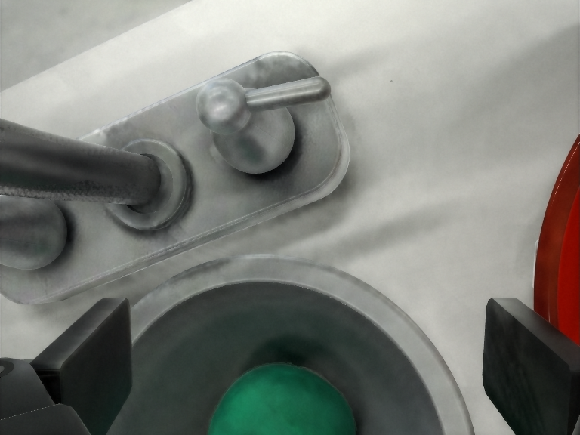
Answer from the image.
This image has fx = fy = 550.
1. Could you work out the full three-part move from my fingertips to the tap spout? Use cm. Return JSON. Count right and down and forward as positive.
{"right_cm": -6.2, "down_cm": -3.5, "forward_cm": 4.6}
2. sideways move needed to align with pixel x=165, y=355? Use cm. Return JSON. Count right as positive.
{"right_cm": -6.3}
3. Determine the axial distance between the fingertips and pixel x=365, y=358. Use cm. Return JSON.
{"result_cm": 12.0}
